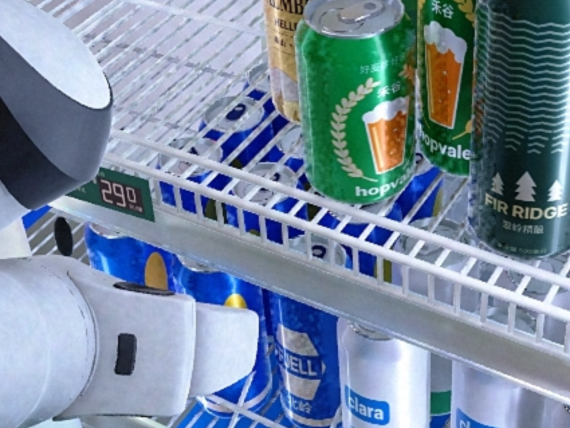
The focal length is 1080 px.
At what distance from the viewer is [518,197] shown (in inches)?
21.49

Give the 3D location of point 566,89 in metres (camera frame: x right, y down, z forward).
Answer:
(0.132, -0.058, 0.500)

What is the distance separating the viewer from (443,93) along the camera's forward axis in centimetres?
59.7

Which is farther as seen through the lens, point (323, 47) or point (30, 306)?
point (323, 47)

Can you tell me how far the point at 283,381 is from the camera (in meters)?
0.858

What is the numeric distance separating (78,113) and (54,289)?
11.0 centimetres

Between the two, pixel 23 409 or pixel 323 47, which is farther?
pixel 323 47

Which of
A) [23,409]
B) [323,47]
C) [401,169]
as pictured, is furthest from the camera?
[401,169]

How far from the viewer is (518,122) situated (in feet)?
1.695

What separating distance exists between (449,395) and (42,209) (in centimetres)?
42.9

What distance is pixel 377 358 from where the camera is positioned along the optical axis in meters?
0.736

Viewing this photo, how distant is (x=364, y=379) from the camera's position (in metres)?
0.754

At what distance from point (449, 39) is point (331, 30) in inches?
2.55

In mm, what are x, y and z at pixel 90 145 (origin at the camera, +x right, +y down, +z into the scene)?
(-89, -31, 493)

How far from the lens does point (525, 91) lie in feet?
1.654

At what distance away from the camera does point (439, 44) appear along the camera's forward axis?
580 mm
